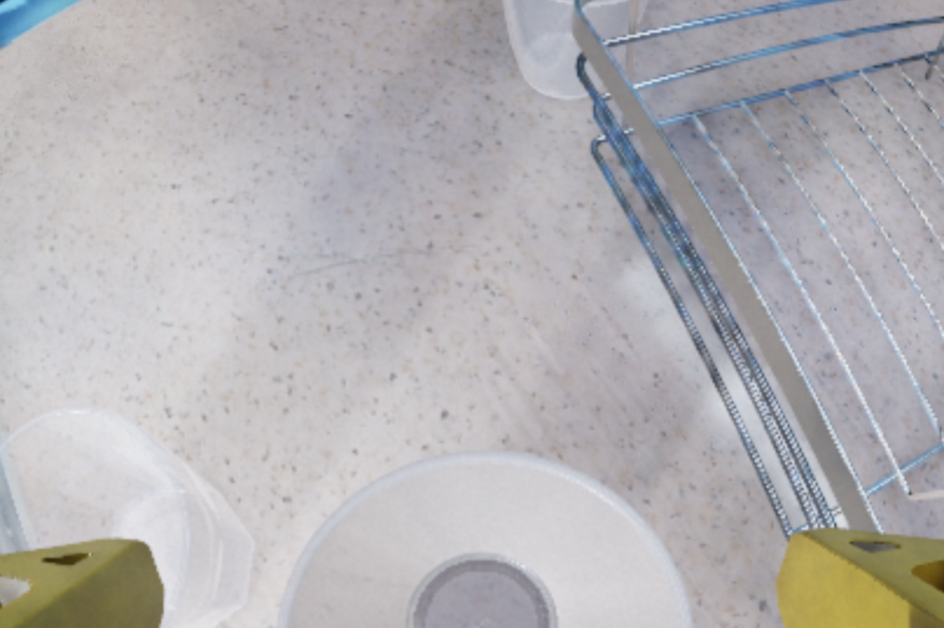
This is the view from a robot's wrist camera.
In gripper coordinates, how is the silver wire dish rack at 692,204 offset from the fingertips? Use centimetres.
Shift 6.8 centimetres right, 2.6 centimetres up and 12.4 centimetres forward.
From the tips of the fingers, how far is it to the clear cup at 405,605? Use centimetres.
That's about 16.4 centimetres.
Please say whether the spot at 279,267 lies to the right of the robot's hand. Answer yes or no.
No
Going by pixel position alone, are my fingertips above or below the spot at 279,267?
In the photo, the fingertips are below the spot at 279,267.
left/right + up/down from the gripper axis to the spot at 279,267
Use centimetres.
In the end effector's frame, pointing the fingers straight at the spot at 279,267 calls for a shift of 8.7 centimetres left and 2.9 centimetres down.
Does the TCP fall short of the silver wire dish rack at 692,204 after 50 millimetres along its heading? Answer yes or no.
Yes
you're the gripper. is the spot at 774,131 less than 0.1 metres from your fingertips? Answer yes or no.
No
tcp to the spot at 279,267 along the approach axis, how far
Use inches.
8.9 inches from the fingertips.
